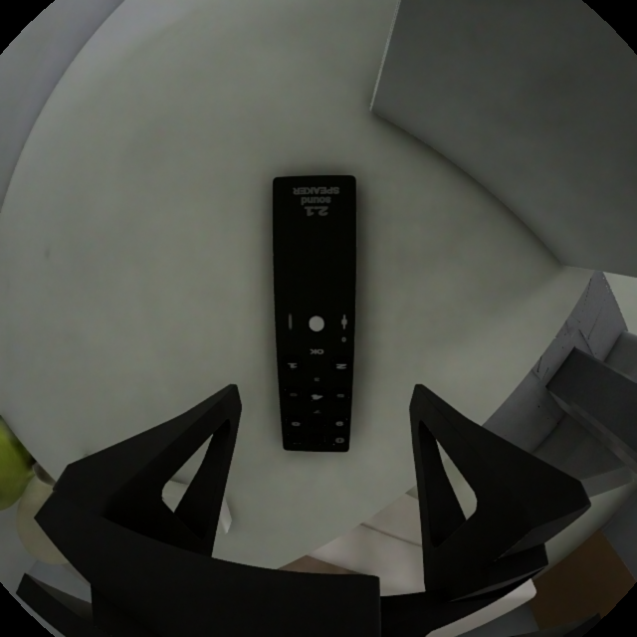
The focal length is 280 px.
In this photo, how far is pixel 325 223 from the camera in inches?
5.01

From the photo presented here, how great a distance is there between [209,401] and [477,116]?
148 millimetres

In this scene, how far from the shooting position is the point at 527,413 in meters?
0.514

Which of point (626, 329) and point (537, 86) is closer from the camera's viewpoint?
point (537, 86)

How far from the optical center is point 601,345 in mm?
466

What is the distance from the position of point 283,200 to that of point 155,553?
0.135 meters

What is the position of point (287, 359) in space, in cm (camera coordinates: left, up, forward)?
(1.6, -2.1, 14.3)

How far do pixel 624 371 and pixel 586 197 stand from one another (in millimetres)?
738

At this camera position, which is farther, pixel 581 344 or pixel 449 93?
pixel 581 344

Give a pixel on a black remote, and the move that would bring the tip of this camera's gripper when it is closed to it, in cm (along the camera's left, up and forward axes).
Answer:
(310, 395), offset (0.7, -0.9, 3.5)

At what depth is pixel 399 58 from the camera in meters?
0.072

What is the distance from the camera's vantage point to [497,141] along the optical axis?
8.7 cm

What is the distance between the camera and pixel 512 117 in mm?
68

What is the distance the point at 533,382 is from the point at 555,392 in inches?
2.47

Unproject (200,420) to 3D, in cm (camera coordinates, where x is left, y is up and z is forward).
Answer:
(3.6, -3.1, 7.8)

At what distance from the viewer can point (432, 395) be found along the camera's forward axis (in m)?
0.092

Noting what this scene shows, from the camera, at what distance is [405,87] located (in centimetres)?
8.9

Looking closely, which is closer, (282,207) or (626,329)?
(282,207)
